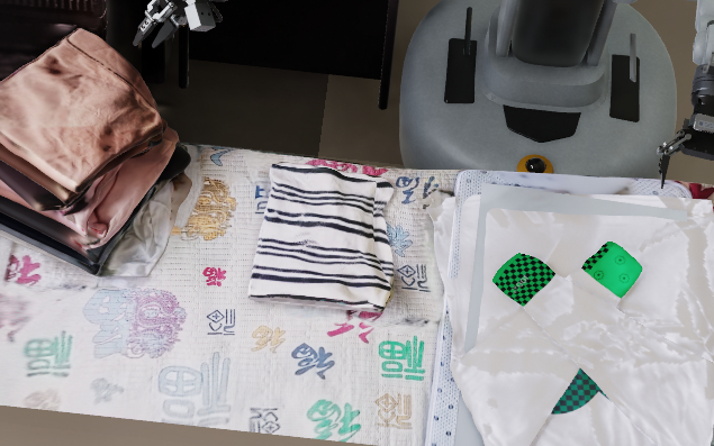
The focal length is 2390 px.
1. If I'm looking through this camera, how far away is the white dotted mat at pixel (x=504, y=178)? No need to be exact.
That's 4.5m.
2. For this image, determine the depth of point (x=441, y=442). No need to be exact.
It's about 4.1m away.
3. What distance separates the white crumpled sheet at pixel (x=630, y=293) from the camera? No need to be exact.
4.3m from the camera.
4. From where this photo was taken, how far away is the brown folded garment at pixel (x=63, y=118)? No need to be exact.
Somewhere near 4.2m.
5. Along the viewing direction, how far away is point (x=326, y=221)? No need to be exact.
About 4.3m.
6. Find the depth of the grey board at pixel (x=508, y=200). No need to be exact.
That's 4.4m.
